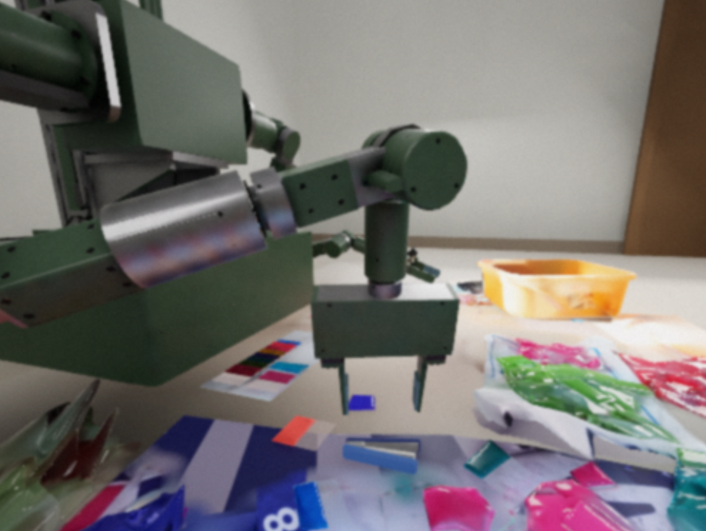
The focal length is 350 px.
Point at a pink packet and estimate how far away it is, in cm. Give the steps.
Position in the image: (473, 518)
Edges: (424, 505), (494, 515)
Apparent span = sqrt((494 - 424)^2 + (515 - 505)^2) = 71 px
True span: about 6.9 cm
Depth = focal length * true span / apparent span = 350 * 6.9 / 71 = 34.0 cm
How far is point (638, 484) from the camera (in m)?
0.402
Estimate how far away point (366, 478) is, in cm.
41.0
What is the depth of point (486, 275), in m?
1.167
